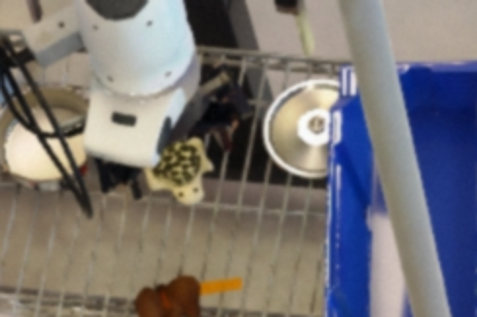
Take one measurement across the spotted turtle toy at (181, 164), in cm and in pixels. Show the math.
True size ≈ 5.2 cm
Endpoints: (170, 190), (193, 138)
Size in the image = √((193 - 170)² + (190 - 138)²) = 57 px
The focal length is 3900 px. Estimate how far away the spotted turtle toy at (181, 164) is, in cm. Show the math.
Distance = focal length × true size / size in the image = 3900 × 5.2 / 57 = 355.8 cm
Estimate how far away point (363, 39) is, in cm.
229.0
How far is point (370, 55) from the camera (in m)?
2.305
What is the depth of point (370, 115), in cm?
237.8
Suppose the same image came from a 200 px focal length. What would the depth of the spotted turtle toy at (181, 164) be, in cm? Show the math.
Distance = focal length × true size / size in the image = 200 × 5.2 / 57 = 18.2 cm
